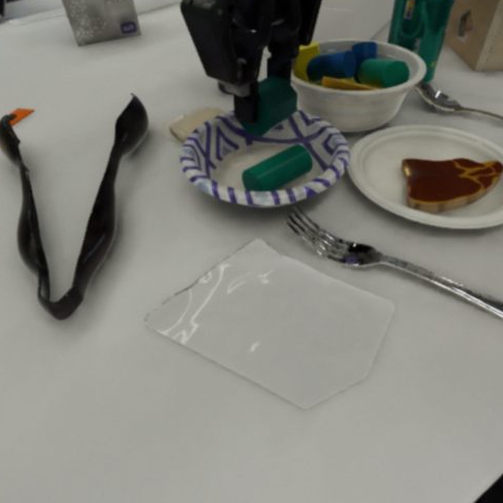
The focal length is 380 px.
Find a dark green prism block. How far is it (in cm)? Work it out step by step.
Pixel: (272, 114)
Opposite edges: (257, 93), (279, 123)
Apparent span = sqrt((279 - 257)^2 + (123 - 93)^2) = 37 px
Physical span ≈ 3.2 cm
Distance = focal length * physical span / apparent span = 380 * 3.2 / 37 = 32.9 cm
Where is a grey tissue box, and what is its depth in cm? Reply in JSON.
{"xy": [96, 11], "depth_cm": 65.9}
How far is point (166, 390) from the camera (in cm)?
21.6
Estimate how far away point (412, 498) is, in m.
0.17
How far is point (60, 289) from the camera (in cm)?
27.4
